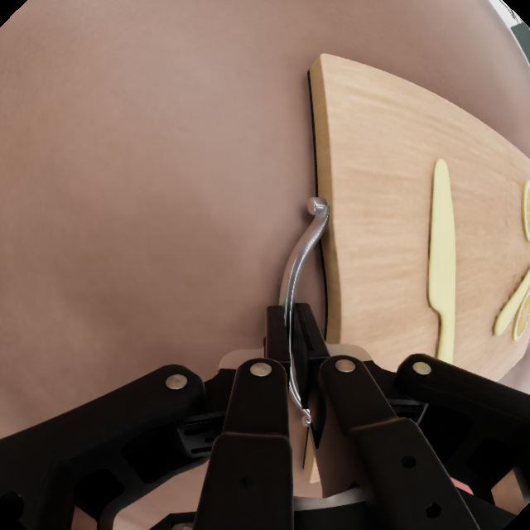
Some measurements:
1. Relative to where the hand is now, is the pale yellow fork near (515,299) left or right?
right
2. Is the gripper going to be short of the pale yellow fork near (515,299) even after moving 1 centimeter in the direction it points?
yes
